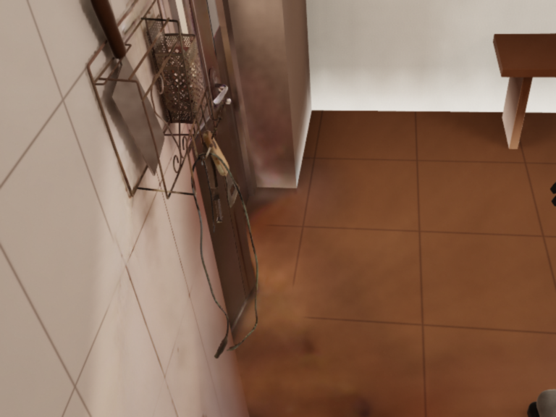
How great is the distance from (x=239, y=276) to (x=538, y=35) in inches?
72.43

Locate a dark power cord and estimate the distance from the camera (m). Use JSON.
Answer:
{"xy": [225, 339], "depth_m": 1.221}

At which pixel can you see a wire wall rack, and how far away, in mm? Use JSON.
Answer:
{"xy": [95, 88], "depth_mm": 841}

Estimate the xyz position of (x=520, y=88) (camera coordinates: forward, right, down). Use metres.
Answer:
(2.817, 1.099, -0.542)

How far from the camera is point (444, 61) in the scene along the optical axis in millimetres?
3135

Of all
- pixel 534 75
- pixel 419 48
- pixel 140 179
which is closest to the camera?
pixel 140 179

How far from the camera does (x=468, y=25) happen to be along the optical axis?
117.84 inches

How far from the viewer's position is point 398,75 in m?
3.222

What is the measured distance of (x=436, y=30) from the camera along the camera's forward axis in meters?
3.030

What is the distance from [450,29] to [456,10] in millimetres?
96

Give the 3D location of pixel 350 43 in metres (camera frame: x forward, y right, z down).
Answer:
(3.140, 0.367, -0.834)

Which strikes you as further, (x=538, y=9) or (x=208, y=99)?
(x=538, y=9)

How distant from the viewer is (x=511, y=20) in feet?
9.669

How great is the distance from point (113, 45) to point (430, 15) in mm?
2432

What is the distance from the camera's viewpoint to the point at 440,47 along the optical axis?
3087 mm

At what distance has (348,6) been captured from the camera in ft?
9.892

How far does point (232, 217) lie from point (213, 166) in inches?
44.22

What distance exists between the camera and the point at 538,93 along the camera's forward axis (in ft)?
10.409
